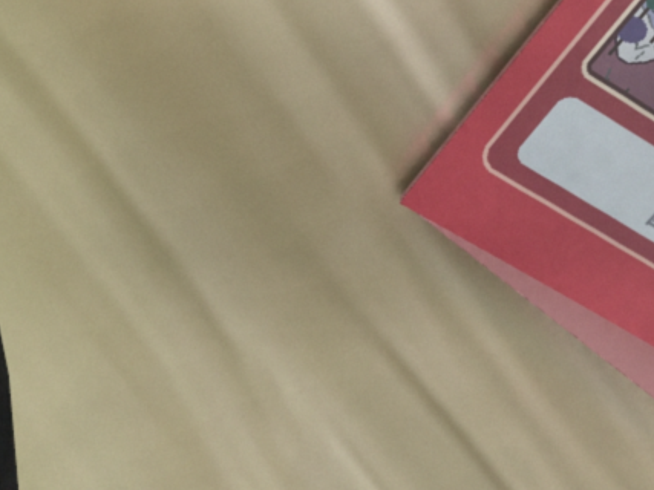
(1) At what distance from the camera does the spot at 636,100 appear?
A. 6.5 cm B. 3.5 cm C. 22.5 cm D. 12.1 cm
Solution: C
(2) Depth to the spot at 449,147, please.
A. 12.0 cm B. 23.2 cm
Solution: B
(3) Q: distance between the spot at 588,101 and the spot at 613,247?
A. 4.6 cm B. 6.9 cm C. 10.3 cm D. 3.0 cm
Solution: D
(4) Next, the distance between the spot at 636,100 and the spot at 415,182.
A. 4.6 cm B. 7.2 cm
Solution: A
